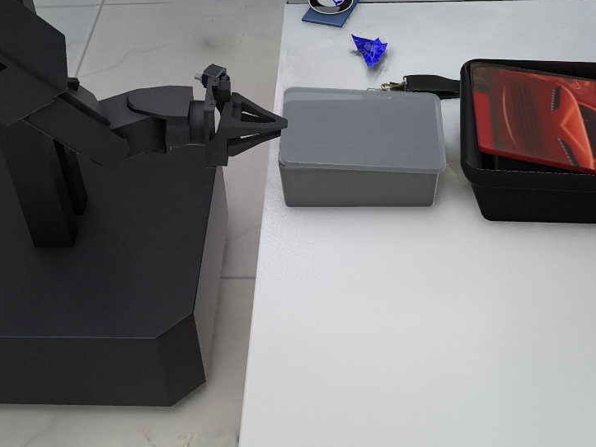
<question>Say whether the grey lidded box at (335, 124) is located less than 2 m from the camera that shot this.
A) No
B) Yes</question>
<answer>B) Yes</answer>
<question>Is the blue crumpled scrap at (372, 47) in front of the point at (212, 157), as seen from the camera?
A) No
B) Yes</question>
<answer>A) No</answer>
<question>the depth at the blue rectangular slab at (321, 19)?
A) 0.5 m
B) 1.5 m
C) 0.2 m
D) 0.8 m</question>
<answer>B) 1.5 m</answer>
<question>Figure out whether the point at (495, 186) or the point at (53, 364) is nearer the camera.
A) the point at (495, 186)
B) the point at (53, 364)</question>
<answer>A) the point at (495, 186)</answer>
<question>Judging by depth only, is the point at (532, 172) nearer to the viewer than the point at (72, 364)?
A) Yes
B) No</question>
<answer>A) Yes</answer>
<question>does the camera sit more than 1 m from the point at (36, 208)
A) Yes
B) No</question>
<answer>A) Yes</answer>
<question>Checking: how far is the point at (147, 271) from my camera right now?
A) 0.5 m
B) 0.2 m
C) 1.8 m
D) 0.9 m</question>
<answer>C) 1.8 m</answer>
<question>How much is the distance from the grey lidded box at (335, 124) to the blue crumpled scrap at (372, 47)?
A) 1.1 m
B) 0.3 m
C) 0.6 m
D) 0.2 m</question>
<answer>B) 0.3 m</answer>
